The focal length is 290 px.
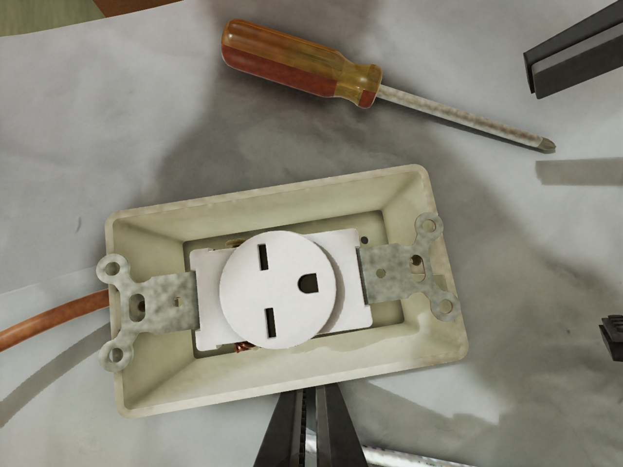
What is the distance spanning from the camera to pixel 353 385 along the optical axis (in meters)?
0.129

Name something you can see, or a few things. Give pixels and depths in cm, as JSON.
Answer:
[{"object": "orange cable", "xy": [96, 298], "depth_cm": 11.2}, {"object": "white electrical outlet", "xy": [271, 271], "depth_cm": 8.0}]

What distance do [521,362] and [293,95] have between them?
0.167 meters

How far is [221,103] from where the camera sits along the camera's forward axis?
5.91 inches

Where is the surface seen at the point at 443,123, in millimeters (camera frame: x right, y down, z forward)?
(67, -56, 149)

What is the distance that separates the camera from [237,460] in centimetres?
12.5

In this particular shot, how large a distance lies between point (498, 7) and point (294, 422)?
221 mm

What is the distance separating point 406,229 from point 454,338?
0.042 metres

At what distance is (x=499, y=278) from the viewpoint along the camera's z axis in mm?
137

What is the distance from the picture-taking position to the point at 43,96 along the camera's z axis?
0.494 ft

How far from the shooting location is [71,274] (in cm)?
13.7

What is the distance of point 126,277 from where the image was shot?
0.278 feet

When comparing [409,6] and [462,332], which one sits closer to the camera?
[462,332]

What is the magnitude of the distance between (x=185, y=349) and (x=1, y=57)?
18.2 centimetres

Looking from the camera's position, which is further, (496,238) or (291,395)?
(496,238)

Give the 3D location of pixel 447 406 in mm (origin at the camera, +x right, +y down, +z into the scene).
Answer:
(60, 76, 128)

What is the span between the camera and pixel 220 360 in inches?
4.67

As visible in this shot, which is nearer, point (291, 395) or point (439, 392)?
point (291, 395)
